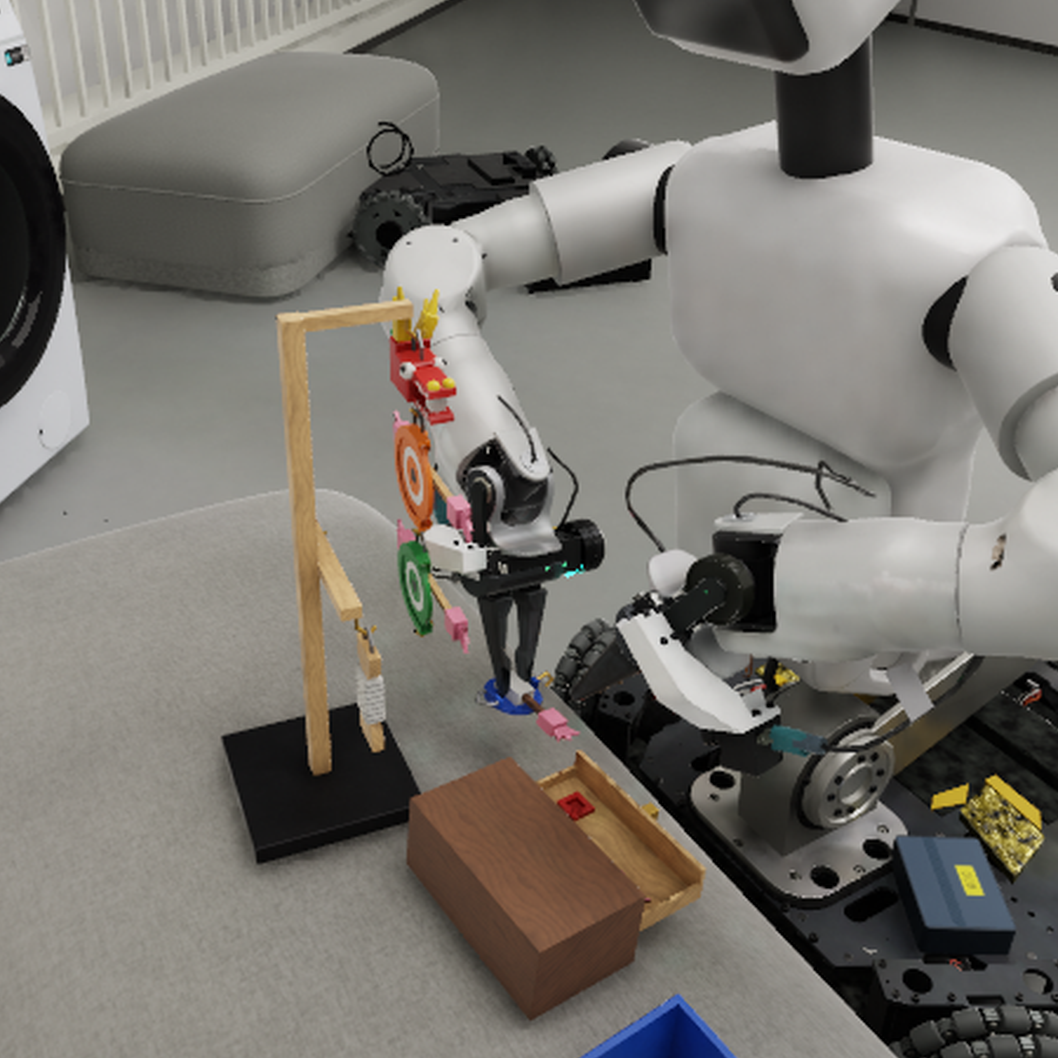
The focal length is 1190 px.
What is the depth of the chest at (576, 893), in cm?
76.9
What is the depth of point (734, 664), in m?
0.70
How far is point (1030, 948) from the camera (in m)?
1.07
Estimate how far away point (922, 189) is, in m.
0.77
